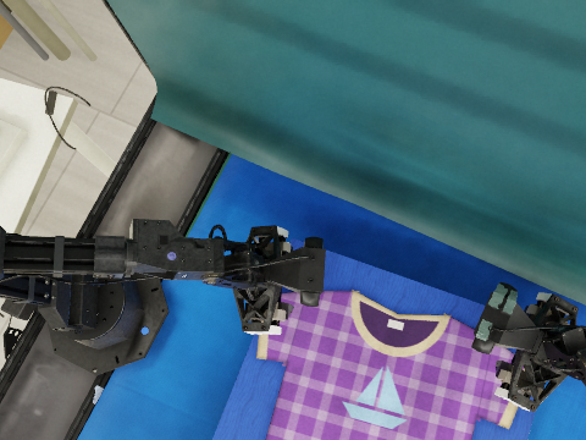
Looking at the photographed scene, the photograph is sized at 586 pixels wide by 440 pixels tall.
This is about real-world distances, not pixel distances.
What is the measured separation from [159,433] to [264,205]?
42.3cm

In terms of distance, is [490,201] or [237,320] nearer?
[490,201]

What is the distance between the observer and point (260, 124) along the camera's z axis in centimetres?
117.2

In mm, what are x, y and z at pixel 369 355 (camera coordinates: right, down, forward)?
(116, 205, 1017)

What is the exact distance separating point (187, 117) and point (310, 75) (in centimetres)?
40.1

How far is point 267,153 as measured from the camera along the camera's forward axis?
47.69 inches

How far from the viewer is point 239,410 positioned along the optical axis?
102.4 centimetres

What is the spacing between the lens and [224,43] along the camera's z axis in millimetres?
946

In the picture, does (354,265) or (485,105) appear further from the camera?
(354,265)

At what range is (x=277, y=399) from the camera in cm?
101.7

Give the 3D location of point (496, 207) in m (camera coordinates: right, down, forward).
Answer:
(0.314, -0.020, 1.028)

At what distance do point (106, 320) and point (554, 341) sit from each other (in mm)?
668

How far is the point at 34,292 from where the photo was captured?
961mm

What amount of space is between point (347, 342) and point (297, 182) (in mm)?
327

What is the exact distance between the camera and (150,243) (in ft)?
2.673

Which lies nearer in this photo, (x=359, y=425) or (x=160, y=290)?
(x=359, y=425)

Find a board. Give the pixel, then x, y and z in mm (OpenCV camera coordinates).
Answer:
(341, 268), at (77, 76, 1065)

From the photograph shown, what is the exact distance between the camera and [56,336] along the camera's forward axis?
3.793 feet
